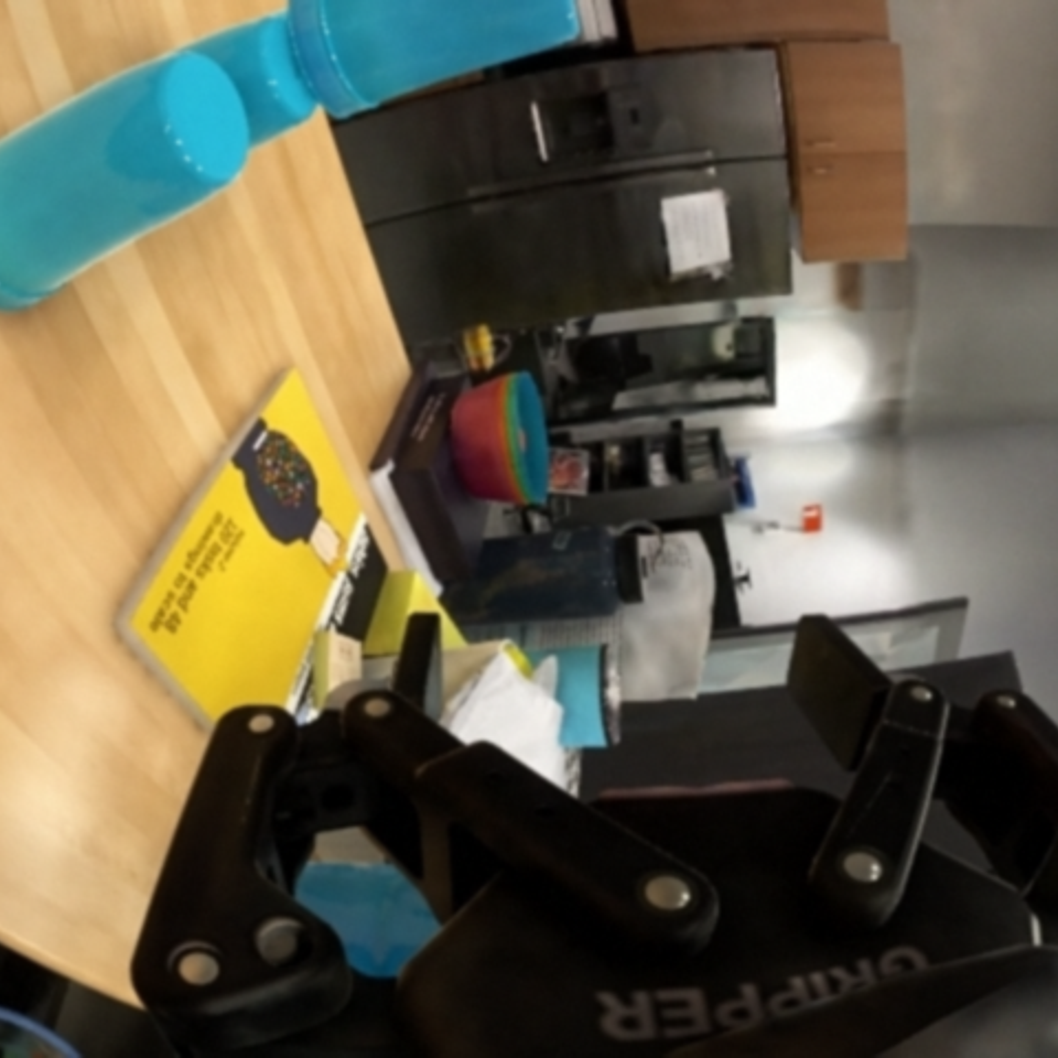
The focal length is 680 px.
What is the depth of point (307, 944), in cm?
6.2
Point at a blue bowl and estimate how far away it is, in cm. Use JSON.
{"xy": [538, 470], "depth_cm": 68.0}
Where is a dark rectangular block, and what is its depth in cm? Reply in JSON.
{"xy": [444, 510], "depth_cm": 57.1}
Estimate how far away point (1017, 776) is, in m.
0.104
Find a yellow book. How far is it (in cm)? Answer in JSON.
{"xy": [212, 607], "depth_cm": 32.1}
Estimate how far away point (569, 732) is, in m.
0.537
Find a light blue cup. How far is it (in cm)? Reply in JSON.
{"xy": [135, 181], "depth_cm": 16.9}
